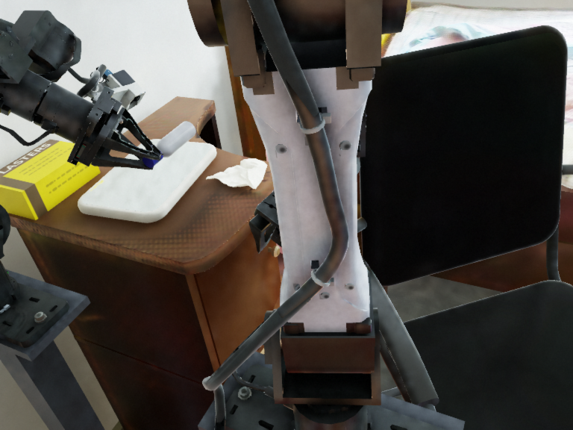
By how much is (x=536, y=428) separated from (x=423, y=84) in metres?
0.57

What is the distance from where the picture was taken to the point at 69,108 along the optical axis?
0.61 meters

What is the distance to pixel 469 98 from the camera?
0.82 m

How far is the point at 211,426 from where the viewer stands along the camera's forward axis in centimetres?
45.6

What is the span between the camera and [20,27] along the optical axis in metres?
0.60

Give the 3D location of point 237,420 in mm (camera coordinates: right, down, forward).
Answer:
(-44, 187, 447)

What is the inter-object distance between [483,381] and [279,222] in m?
0.71

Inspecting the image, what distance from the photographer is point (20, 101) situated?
1.932 feet

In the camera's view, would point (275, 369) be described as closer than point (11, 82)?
Yes

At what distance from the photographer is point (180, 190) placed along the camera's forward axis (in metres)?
0.79

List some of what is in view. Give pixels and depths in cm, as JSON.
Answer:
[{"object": "white crumpled tissue", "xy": [252, 173], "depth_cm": 82.1}, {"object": "small bottle", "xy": [164, 146], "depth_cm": 68.7}]

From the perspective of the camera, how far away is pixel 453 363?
34.88 inches

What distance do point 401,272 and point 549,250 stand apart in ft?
1.18

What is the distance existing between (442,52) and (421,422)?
1.892 feet

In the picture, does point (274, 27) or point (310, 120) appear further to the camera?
point (310, 120)

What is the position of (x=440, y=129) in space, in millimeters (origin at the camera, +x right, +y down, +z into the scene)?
(261, -145, 835)

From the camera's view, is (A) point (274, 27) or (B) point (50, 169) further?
(B) point (50, 169)

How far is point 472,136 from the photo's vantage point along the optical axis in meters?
0.86
